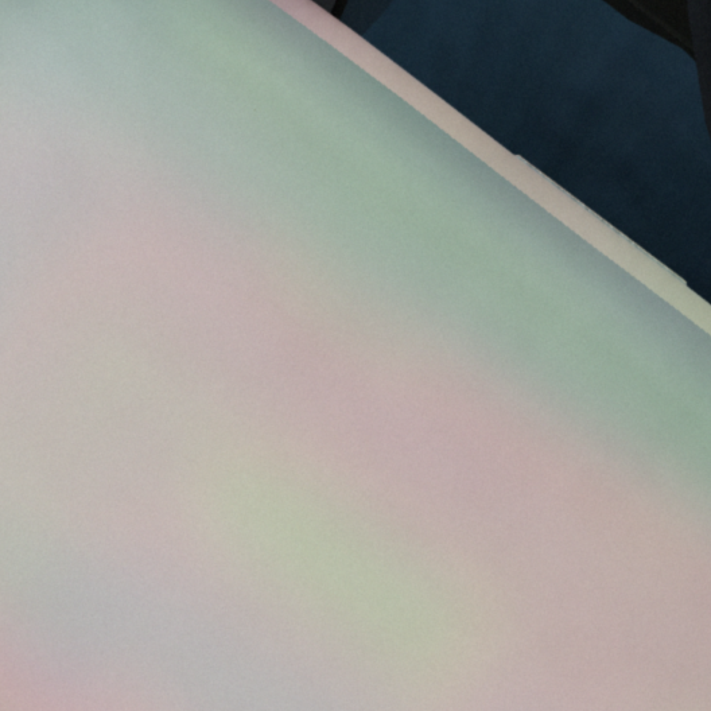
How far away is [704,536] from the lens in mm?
432

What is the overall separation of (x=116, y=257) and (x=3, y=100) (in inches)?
1.03

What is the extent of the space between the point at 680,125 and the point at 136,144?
0.475 feet

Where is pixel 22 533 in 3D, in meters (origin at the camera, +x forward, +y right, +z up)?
(0.437, -0.044, -0.023)

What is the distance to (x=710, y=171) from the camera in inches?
21.94

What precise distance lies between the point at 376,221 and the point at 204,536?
0.047 m

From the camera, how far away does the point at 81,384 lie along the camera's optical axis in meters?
0.438

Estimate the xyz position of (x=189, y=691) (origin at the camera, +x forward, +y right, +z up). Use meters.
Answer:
(0.434, -0.022, -0.044)

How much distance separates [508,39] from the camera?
56.1 cm

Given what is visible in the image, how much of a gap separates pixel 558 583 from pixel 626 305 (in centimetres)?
3.8

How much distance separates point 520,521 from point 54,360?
0.065 metres

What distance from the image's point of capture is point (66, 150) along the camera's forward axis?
441 millimetres

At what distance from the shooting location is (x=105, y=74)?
441mm

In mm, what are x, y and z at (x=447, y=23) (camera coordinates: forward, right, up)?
(562, 16, 56)

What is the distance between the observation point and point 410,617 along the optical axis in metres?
0.433

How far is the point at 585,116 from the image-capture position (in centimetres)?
55.9

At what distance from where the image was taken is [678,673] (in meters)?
0.430

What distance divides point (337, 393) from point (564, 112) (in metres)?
0.137
